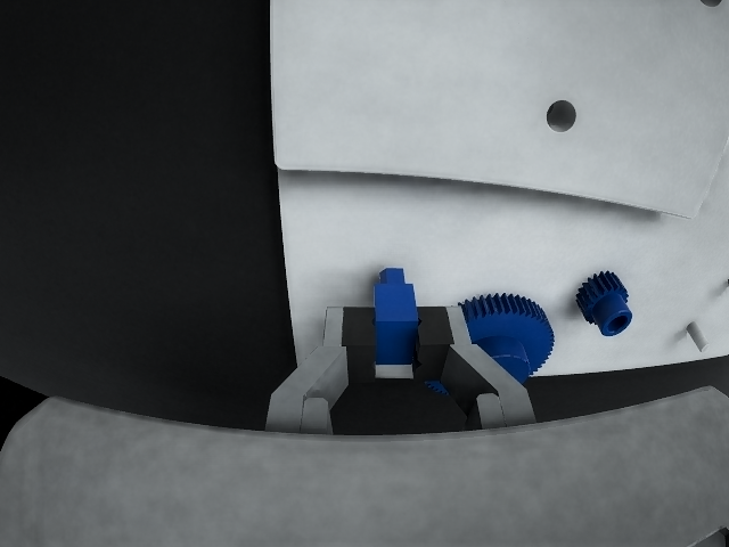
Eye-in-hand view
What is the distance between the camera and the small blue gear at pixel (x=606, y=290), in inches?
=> 4.9 in
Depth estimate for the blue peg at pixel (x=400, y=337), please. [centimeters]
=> 10.5 cm
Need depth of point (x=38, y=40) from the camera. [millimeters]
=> 73 mm
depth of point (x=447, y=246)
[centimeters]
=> 12.4 cm
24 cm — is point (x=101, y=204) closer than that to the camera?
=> yes
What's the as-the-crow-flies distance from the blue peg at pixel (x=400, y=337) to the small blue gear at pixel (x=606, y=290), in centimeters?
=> 8.9 cm
